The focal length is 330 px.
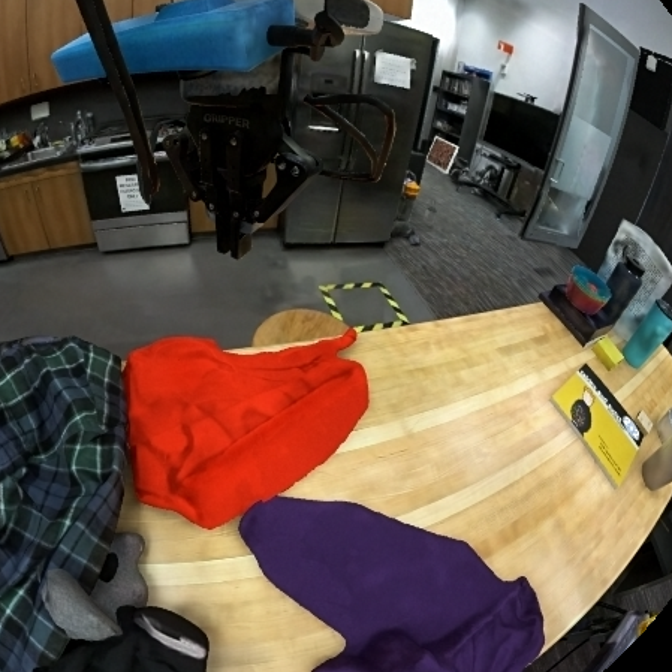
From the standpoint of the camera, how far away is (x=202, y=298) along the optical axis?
2.007 meters

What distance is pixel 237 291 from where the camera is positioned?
83.41 inches

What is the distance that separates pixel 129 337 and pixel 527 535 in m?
1.969

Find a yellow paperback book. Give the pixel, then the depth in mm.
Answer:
(591, 422), 500 mm

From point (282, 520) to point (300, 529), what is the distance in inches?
0.91

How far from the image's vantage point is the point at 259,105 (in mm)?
162

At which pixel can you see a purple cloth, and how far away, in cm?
(445, 614), 28.3 cm

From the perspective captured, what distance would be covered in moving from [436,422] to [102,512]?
0.441 meters

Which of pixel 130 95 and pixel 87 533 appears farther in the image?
pixel 87 533

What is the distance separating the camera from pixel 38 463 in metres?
0.246

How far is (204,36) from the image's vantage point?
6.9cm

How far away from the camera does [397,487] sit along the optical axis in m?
0.397

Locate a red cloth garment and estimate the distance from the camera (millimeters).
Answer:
[193,466], 342 millimeters

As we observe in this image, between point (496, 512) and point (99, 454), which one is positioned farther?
point (496, 512)

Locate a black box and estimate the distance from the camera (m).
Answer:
[596, 330], 0.630 m

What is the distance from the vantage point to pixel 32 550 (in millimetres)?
162

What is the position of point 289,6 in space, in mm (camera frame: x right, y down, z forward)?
(-11, -116, 76)

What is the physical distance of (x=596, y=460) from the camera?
1.477 ft

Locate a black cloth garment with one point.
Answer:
(148, 660)

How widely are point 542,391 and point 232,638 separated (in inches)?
24.11

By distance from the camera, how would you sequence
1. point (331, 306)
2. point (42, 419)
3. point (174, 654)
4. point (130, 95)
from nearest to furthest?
point (130, 95), point (174, 654), point (42, 419), point (331, 306)

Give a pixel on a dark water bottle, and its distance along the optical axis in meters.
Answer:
(627, 276), 0.621 meters

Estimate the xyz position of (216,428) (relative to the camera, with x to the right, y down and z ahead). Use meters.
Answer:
(-0.142, 0.115, 0.377)
